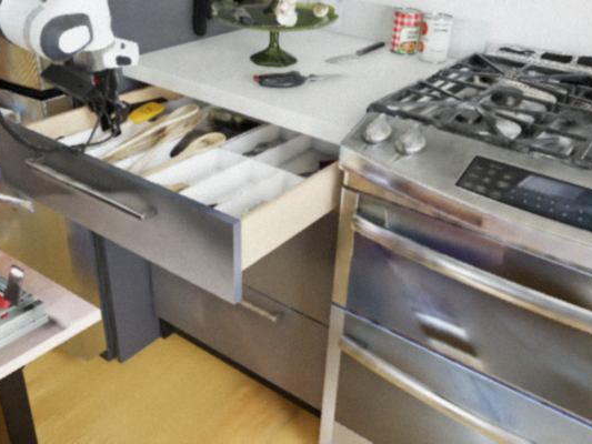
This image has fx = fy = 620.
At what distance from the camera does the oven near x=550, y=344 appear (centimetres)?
106 centimeters

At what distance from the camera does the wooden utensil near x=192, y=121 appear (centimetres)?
143 centimeters

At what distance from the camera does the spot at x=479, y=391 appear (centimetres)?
119 centimeters

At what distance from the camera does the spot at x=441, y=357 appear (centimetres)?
122 centimeters

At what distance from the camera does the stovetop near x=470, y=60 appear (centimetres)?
152 centimeters

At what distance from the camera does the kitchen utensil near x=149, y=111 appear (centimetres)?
149 centimeters

